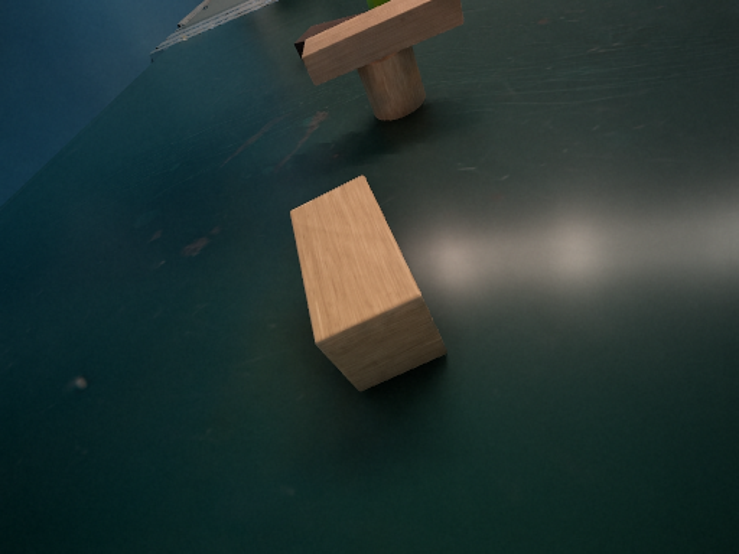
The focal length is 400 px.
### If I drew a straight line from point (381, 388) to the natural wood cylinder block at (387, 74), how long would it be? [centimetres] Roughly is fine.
15 centimeters

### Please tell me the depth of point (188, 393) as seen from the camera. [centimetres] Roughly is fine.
14 centimeters

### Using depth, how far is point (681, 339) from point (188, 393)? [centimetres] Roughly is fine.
15 centimeters

